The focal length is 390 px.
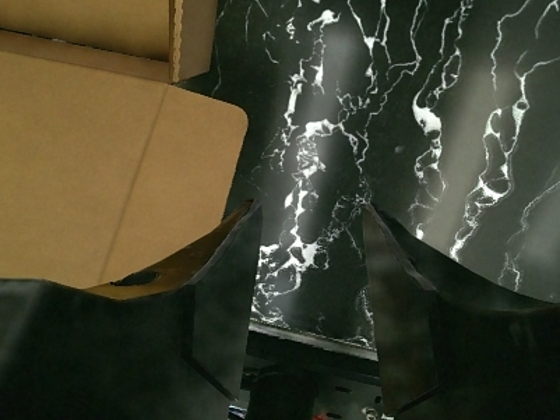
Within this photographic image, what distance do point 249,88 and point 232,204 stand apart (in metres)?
0.102

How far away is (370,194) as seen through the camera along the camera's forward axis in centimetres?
32.1

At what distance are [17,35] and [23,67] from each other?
0.242 ft

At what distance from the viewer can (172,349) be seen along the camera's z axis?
71mm

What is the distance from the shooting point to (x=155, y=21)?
28.5 centimetres

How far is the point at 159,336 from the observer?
65mm

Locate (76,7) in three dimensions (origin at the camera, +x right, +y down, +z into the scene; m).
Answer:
(-0.151, -0.150, 0.289)

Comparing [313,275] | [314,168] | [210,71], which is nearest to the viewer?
[210,71]

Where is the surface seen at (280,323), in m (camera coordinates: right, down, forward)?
(0.000, 0.113, 0.401)

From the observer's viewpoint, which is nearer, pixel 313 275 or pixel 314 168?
pixel 314 168

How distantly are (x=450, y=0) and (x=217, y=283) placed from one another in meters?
0.255

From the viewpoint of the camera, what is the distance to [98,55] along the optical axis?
0.920 feet

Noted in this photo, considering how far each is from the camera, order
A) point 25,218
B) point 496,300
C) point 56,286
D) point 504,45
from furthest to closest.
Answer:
point 504,45 > point 25,218 > point 496,300 > point 56,286

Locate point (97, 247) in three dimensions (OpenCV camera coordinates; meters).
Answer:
(-0.100, 0.020, 0.220)

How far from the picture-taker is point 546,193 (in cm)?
29.6

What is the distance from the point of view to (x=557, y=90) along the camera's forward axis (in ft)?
0.861

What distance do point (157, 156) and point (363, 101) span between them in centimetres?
15.4

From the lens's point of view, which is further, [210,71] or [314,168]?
[314,168]

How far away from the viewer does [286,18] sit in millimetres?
271

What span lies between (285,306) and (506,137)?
0.244 metres

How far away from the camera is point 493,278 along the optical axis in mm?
338

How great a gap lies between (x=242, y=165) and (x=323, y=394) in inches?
9.45

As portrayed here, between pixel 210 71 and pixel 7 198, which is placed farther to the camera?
pixel 210 71
